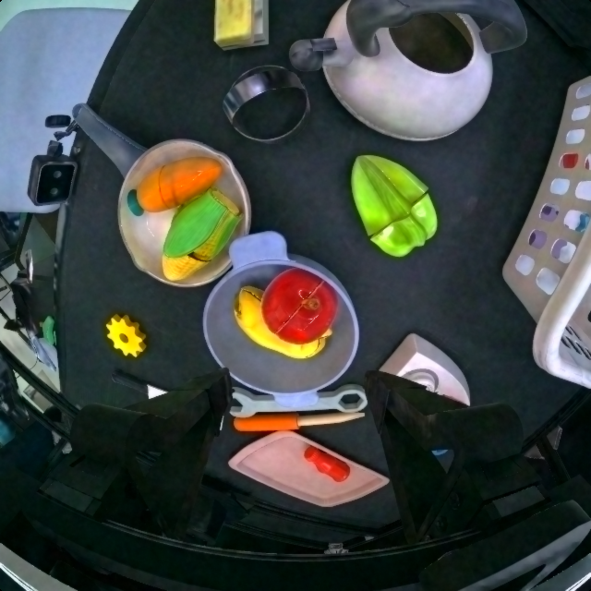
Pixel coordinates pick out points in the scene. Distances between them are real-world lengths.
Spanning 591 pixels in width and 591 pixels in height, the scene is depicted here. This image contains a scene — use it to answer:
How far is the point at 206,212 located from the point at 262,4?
0.167m

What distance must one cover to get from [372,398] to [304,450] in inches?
11.39

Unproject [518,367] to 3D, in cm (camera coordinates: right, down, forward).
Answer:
(27.1, 8.7, 26.8)

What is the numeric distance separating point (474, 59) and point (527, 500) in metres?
0.196

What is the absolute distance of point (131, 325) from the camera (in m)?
0.280

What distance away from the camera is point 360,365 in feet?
0.924

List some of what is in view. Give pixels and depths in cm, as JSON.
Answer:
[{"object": "toy carrot", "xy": [151, 188], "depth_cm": 18.4}, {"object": "white pot", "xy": [382, 66], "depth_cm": 11.8}, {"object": "red toy", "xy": [297, 284], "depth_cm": 18.7}]

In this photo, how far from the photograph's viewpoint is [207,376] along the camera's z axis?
0.377ft

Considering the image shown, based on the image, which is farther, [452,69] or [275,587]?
[452,69]

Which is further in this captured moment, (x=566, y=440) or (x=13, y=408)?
(x=13, y=408)

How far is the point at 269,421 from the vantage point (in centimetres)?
30.9

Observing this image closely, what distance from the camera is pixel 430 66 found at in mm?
154

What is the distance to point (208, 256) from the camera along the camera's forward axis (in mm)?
208

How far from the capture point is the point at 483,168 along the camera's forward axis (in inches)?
7.35

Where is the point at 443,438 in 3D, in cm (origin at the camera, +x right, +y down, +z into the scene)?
(3.8, 3.7, 6.1)

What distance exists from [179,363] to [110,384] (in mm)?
152

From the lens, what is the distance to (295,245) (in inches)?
9.21

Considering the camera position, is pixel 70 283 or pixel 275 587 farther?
pixel 70 283
